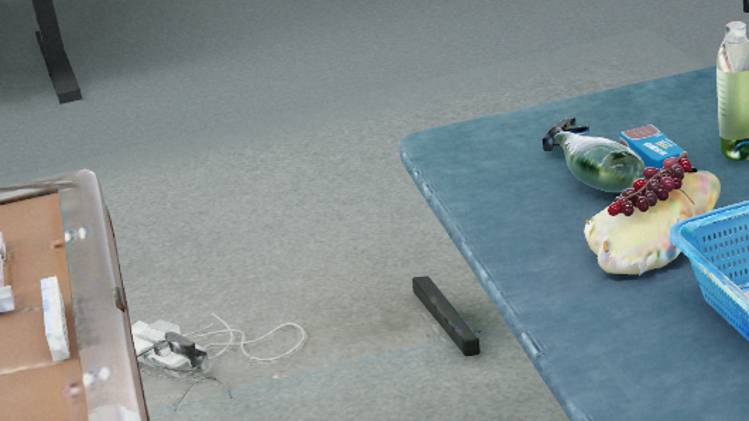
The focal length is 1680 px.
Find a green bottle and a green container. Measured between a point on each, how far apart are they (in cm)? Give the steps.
Green bottle: at (744, 61), depth ≈ 243.1 cm
Green container: at (618, 164), depth ≈ 239.3 cm
Difference in the image plane ≈ 24.1 cm
Depth difference = 243.1 - 239.3 = 3.8 cm
Distance = √(difference in the image plane² + depth difference²) = √(24.1² + 3.8²) = 24.4 cm
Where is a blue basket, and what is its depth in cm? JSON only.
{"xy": [681, 233], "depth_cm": 211.6}
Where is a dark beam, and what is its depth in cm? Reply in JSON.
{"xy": [427, 298], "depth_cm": 367.8}
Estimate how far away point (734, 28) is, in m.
2.421
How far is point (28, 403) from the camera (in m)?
2.122
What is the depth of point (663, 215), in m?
2.233
